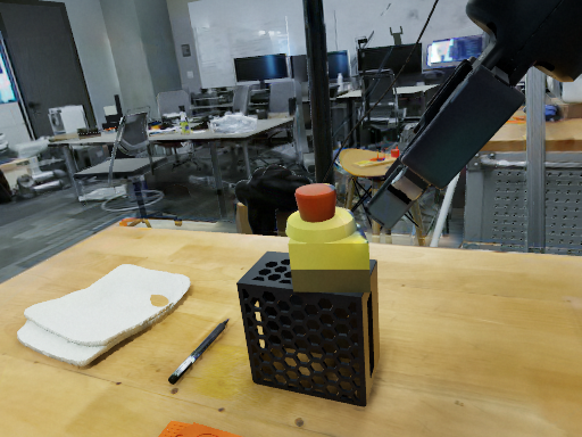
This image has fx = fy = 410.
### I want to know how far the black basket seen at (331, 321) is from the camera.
49.3 cm

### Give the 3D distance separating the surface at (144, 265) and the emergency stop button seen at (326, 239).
54.6 cm

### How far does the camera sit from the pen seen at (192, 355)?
52.4 cm

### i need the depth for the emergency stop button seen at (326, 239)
38.1 cm

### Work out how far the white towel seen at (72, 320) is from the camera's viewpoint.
62.2 cm

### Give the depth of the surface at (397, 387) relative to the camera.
45.5 cm

